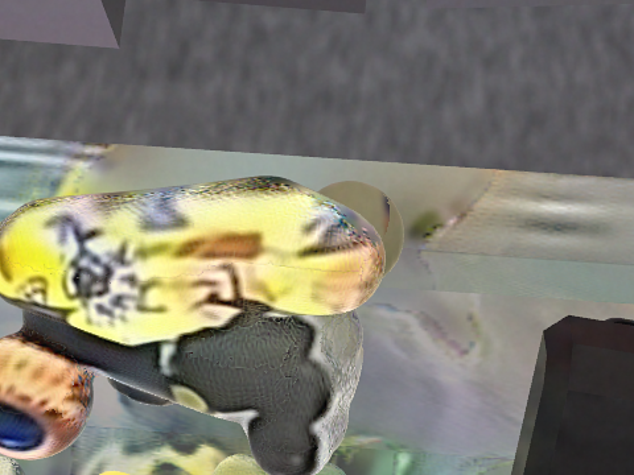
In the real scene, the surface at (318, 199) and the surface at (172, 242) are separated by 4.3cm, point to point.
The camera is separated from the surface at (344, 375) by 92.5cm.
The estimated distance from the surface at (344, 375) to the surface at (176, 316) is 5.7cm.
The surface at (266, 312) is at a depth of 90.6cm.
